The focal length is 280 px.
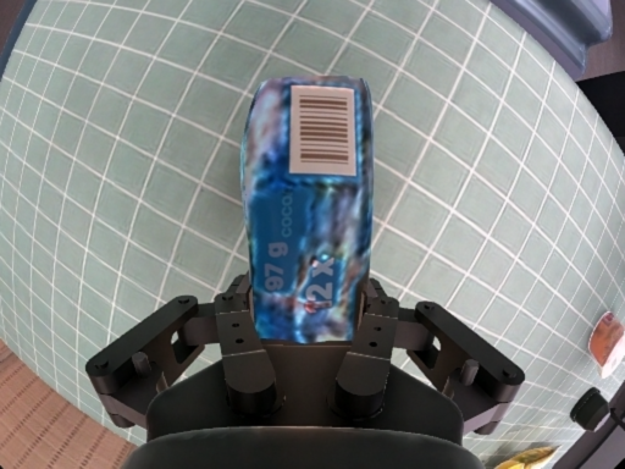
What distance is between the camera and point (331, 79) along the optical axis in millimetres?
103

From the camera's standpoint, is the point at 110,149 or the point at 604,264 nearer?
the point at 110,149

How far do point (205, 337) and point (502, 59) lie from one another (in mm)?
312

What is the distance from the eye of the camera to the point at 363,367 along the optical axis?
0.208 feet

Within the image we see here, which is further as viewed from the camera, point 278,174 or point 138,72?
point 138,72

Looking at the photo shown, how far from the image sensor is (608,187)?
207mm

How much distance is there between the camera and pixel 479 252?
0.720ft

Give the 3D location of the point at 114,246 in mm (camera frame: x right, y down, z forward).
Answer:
(-183, 11, 213)

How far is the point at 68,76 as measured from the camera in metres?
0.17

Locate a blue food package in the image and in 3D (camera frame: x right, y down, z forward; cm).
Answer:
(309,120), at (-0.1, -4.6, 10.5)

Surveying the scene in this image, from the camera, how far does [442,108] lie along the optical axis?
0.19m

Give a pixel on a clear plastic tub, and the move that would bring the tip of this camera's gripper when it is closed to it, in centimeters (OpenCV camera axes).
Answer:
[597, 345], offset (42.6, 13.4, 7.8)

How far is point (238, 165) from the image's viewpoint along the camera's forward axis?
0.660ft

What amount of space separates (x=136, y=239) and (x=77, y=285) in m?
0.11

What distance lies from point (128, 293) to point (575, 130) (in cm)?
49.6

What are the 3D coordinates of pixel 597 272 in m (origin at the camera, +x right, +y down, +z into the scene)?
(0.383, 0.052, 0.231)

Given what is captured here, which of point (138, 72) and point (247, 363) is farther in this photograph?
point (138, 72)

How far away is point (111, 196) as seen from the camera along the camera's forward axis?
7.98 inches

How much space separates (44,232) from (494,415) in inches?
15.27
